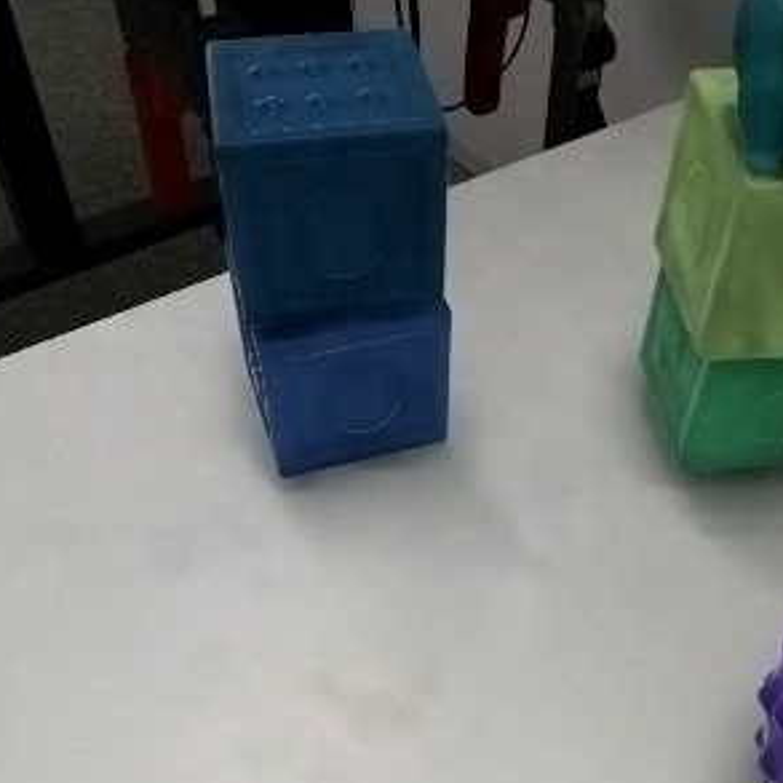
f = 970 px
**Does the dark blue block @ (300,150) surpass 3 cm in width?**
Yes.

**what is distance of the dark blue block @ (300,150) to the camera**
Around 22.3 cm.

